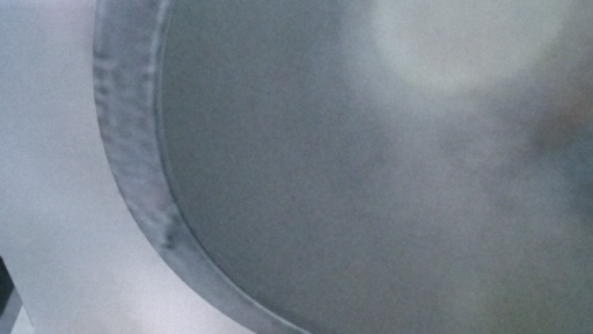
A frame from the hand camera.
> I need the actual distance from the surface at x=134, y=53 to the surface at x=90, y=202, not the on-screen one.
about 3.8 cm
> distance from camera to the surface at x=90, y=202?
about 11.4 cm
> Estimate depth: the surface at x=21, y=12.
about 8.8 cm
